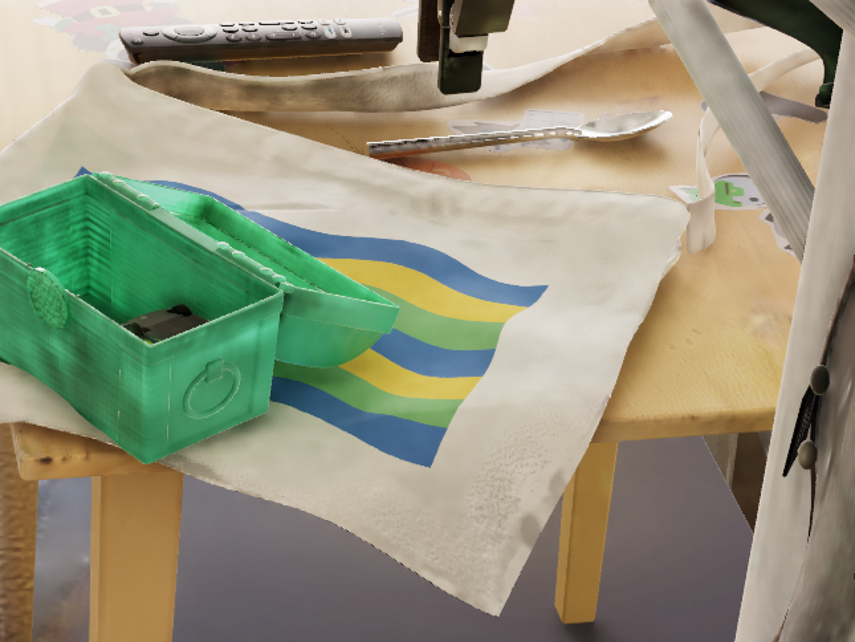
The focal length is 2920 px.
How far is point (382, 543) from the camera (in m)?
1.239
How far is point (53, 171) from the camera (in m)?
1.472
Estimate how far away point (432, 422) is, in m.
1.273
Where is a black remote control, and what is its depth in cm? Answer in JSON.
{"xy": [336, 41], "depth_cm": 159.1}
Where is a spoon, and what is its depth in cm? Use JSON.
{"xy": [631, 122], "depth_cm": 153.4}
